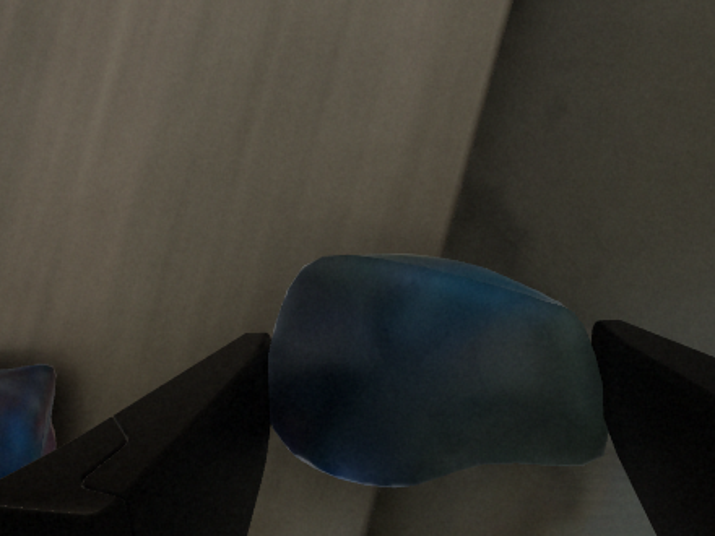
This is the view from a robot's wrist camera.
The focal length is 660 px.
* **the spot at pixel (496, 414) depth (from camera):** 0.103 m
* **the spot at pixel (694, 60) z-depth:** 0.181 m
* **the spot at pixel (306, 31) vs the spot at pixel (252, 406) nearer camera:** the spot at pixel (252, 406)
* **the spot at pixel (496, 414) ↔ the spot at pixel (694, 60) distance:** 0.135 m
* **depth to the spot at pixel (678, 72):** 0.181 m
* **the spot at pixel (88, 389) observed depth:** 0.158 m
